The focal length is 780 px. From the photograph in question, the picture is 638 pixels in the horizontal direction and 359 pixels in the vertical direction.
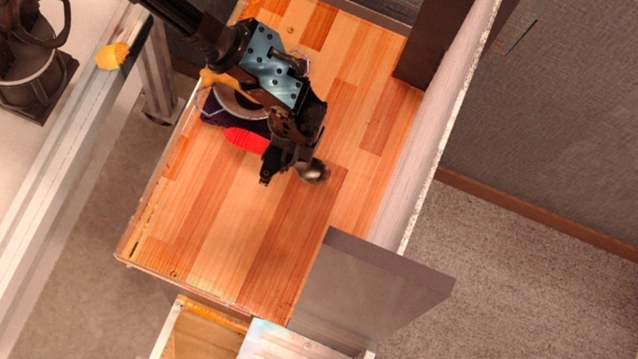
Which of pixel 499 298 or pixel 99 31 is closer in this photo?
pixel 99 31

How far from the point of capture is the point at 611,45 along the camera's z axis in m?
0.946

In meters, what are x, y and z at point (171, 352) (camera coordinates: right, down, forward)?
(-0.180, 0.211, 0.958)

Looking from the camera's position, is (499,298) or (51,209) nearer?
(51,209)

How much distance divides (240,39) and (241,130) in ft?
0.756

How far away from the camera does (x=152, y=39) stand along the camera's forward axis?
1.137 meters

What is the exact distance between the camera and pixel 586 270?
4.900 ft

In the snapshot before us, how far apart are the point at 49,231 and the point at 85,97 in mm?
342

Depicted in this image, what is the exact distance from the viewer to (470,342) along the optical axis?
4.695 ft

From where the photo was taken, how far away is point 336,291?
0.583 metres

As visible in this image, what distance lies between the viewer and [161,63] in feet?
4.039

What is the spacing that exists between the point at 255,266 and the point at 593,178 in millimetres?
658

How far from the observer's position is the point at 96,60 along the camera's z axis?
0.947 m

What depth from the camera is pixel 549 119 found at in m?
1.159

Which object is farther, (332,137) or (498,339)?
(498,339)

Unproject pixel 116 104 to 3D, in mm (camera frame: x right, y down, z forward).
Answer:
(-338, -126, 1310)

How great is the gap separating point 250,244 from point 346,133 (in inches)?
6.98
